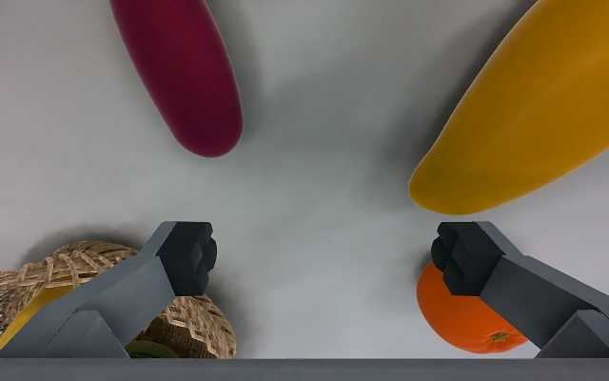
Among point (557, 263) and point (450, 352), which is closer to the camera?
point (557, 263)

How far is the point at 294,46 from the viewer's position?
13.8 centimetres

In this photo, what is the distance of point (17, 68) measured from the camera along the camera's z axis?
14.8cm

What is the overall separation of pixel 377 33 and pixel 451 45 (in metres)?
0.04

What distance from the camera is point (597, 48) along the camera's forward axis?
0.09m

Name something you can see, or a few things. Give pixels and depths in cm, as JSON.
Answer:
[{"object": "dark red vegetable", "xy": [209, 125], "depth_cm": 12.6}]

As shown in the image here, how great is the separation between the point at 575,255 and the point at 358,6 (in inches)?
9.75

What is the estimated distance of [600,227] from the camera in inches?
7.47

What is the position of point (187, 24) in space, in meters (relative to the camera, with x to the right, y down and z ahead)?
(-0.048, -0.068, 0.105)

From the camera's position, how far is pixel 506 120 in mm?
107

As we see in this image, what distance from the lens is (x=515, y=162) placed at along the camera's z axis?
0.11 m

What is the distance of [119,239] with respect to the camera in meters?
0.21

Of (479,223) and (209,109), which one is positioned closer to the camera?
(479,223)

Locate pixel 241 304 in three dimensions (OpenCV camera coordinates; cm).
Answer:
(-6.1, 10.9, 24.7)

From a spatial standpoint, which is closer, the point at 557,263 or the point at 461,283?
the point at 461,283

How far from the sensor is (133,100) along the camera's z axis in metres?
0.15

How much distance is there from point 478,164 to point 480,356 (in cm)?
27.3

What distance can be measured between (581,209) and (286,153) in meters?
0.21
